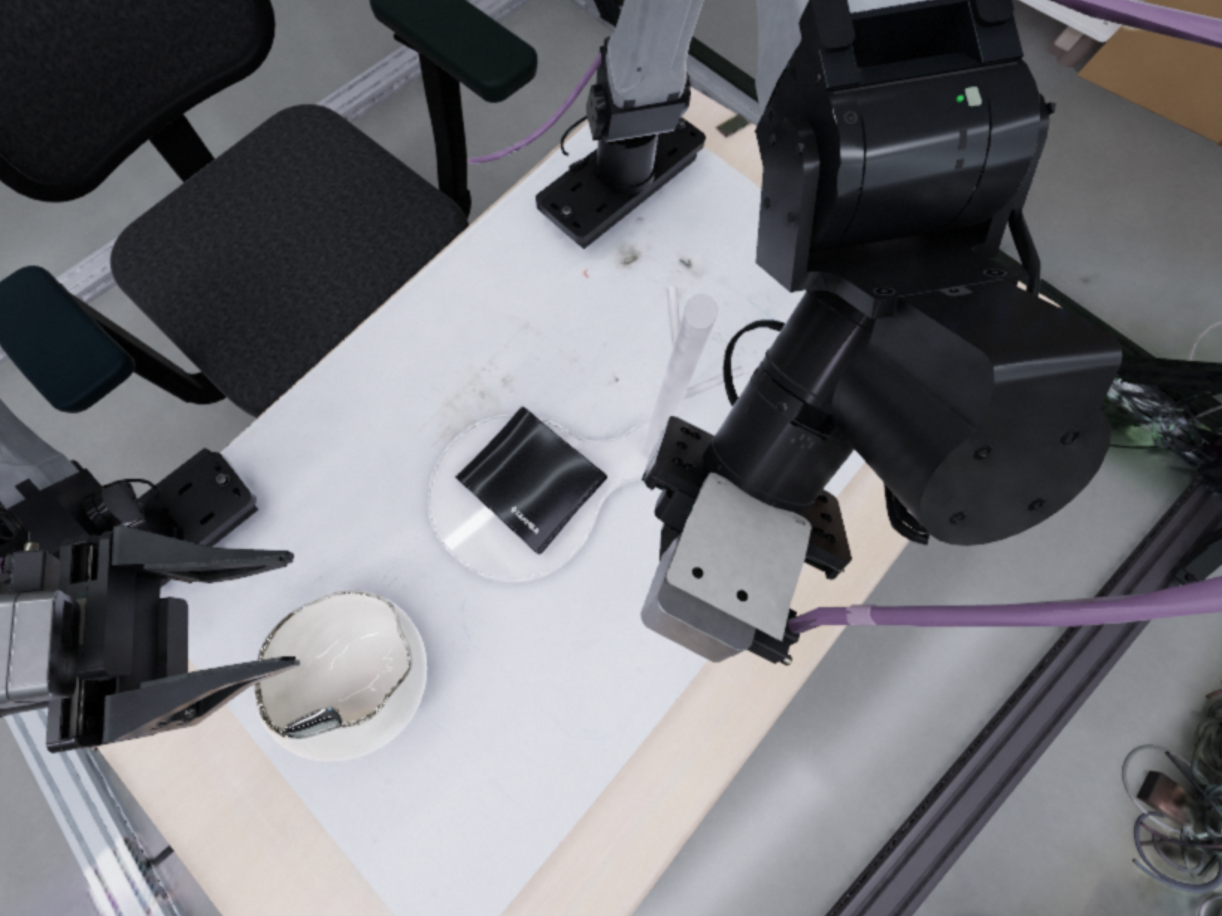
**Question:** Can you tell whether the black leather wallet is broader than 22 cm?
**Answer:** no

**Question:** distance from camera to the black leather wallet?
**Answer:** approximately 57.0 cm

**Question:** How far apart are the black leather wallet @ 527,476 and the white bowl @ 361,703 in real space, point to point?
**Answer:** approximately 25.4 cm

